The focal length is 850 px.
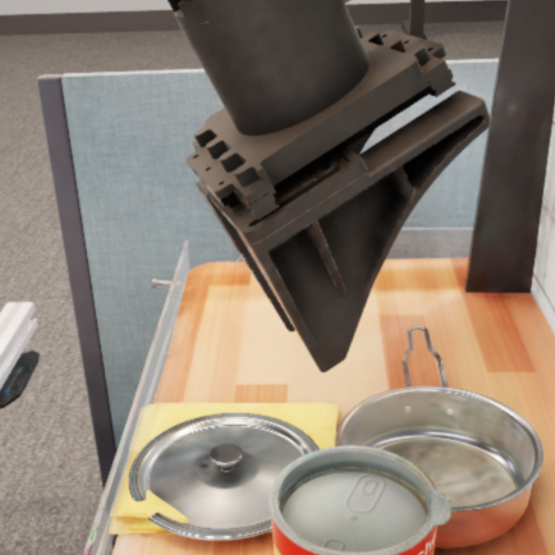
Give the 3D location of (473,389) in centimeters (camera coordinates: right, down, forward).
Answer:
(11.2, 6.4, 48.5)

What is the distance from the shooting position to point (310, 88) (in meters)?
0.304

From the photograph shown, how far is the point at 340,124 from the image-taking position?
303mm

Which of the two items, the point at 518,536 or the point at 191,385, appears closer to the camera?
the point at 518,536

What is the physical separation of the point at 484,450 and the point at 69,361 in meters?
1.208

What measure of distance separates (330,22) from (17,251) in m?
1.802

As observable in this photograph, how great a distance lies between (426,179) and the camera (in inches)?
12.54

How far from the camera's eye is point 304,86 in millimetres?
303

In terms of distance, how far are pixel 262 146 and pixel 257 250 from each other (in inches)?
1.48

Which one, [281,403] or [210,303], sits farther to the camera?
[210,303]

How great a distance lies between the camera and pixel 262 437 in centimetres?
44.0

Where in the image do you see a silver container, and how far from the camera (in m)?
[459,449], 0.434 m

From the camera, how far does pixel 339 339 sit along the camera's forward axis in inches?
13.87

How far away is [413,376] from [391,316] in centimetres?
7.4

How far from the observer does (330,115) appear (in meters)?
0.302

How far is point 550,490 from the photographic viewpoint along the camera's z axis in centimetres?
40.5

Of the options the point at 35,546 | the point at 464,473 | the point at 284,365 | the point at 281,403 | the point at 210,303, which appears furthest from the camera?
the point at 35,546

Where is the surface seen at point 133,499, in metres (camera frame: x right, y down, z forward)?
(-0.068, 0.105, 0.397)
